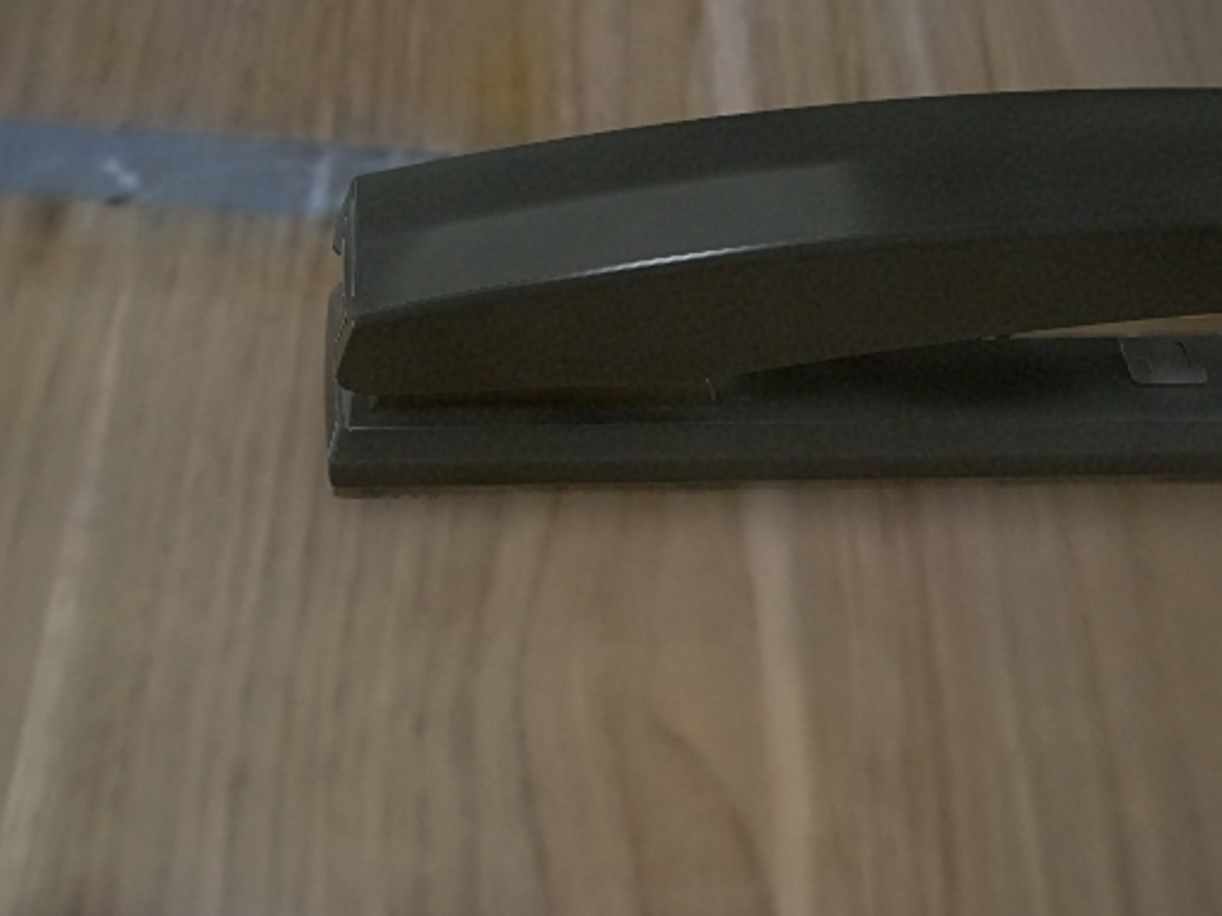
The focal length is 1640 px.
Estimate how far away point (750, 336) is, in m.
0.242
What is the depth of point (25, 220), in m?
0.288
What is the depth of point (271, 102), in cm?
31.1
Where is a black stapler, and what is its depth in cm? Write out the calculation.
Location: (979, 362)
Opposite edges: (830, 103), (836, 479)
Apparent size = √((836 - 830)² + (479 - 103)²) = 376 px
Real size ≈ 5.9 cm
Distance from the camera = focal length · real size / apparent size = 1640 · 5.9 / 376 = 25.7 cm
